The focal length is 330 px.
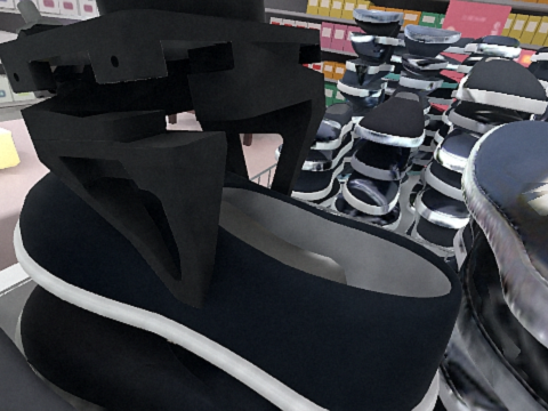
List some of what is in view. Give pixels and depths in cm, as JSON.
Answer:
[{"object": "dark slipper", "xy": [394, 117], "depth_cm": 48.3}]

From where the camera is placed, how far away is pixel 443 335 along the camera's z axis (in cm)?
10.3

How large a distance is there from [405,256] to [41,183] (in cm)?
18.7

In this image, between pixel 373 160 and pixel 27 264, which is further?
pixel 373 160

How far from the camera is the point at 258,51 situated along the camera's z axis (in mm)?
103

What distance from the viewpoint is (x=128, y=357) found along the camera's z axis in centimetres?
17.7

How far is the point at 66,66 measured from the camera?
0.498 feet

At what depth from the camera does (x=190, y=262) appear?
0.380 ft

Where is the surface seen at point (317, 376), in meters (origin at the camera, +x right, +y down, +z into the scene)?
(0.015, 0.059, 0.112)

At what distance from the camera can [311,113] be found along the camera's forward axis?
5.56 inches

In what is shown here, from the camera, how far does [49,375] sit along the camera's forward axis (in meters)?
0.20

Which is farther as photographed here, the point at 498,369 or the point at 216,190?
the point at 498,369

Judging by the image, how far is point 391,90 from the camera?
97.6 centimetres

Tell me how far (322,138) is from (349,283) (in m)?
0.41

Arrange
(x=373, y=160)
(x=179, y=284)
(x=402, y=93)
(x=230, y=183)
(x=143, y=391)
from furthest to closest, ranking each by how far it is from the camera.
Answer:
(x=402, y=93), (x=373, y=160), (x=143, y=391), (x=230, y=183), (x=179, y=284)

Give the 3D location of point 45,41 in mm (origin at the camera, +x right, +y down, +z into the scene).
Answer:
(-58, -41, 84)

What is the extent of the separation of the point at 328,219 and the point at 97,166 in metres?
0.09

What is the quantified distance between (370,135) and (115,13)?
425 millimetres
